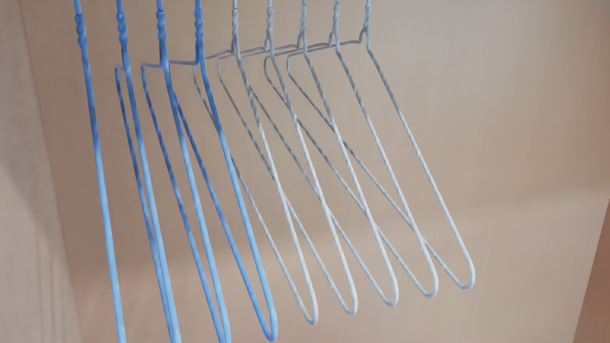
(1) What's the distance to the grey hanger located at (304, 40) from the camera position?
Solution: about 48.7cm
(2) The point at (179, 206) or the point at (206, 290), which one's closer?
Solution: the point at (206, 290)
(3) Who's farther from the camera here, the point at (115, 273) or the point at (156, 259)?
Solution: the point at (156, 259)
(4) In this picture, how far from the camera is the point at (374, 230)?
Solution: about 40.6cm
